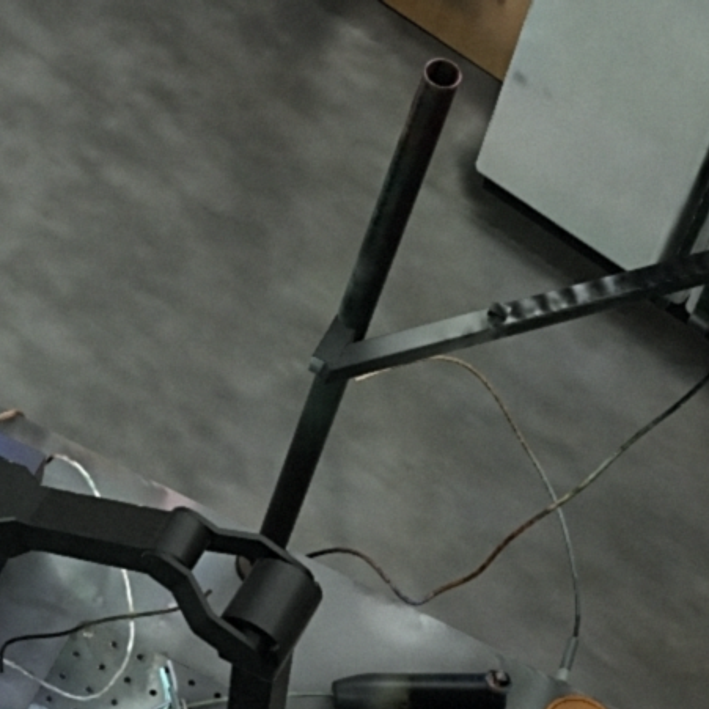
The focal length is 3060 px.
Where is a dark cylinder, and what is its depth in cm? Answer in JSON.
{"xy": [365, 701], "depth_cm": 265.9}
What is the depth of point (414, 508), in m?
3.80
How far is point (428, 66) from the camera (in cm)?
215.0
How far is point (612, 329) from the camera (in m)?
3.96
